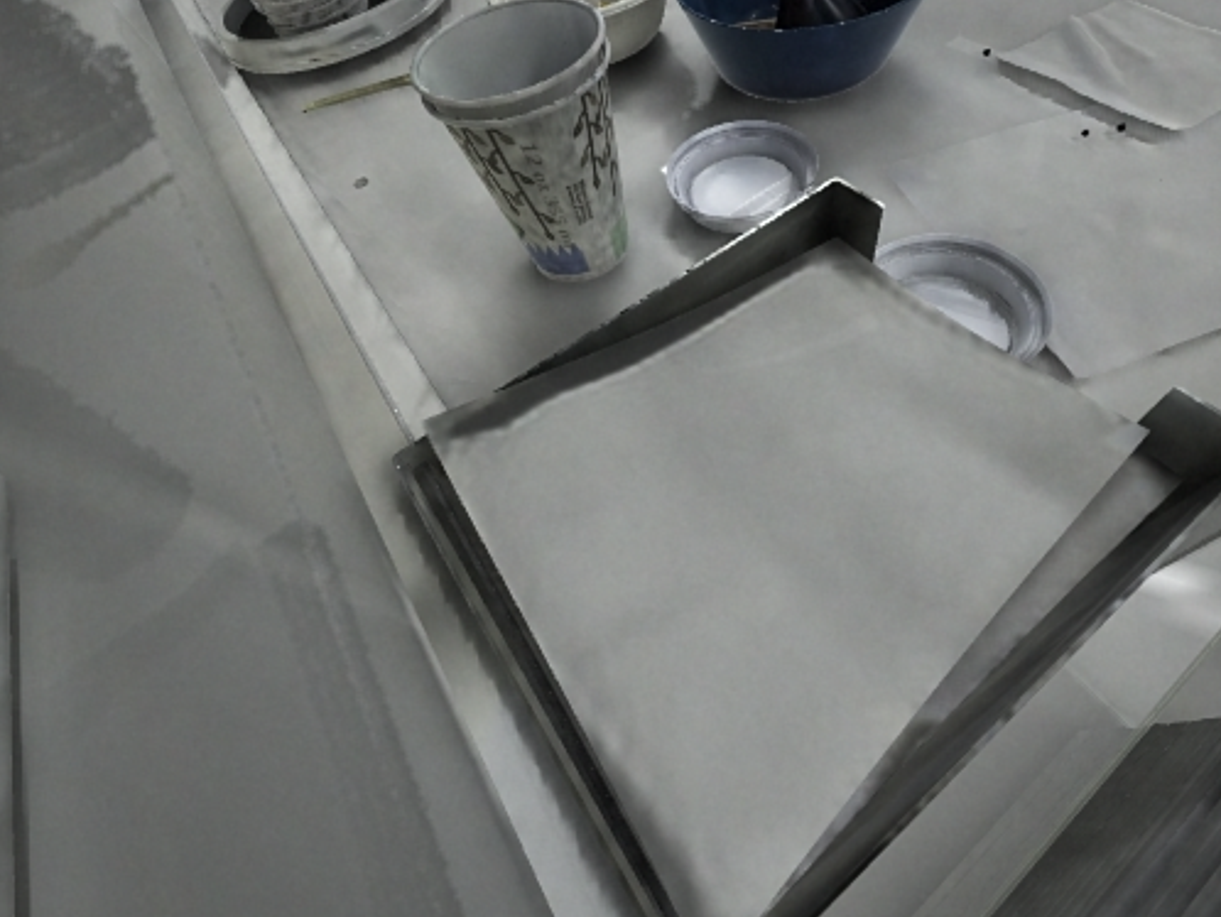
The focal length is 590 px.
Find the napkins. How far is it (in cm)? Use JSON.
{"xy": [802, 425], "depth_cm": 17.5}
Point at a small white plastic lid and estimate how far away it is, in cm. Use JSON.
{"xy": [761, 180], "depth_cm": 37.1}
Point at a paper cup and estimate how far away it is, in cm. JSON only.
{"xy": [513, 126], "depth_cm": 25.4}
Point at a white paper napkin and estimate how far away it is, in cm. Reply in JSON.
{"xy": [1045, 187], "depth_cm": 33.8}
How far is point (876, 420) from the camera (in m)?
0.174
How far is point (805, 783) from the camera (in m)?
0.112
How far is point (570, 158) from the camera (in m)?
0.277
